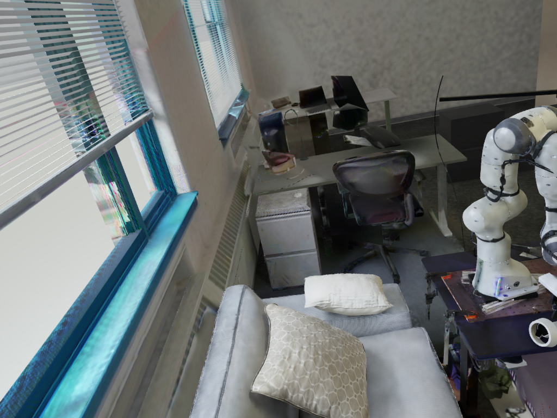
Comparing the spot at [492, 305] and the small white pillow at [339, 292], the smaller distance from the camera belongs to the spot at [492, 305].
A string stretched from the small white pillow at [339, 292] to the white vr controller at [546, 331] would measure 86 cm.
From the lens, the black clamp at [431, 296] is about 178 cm away.
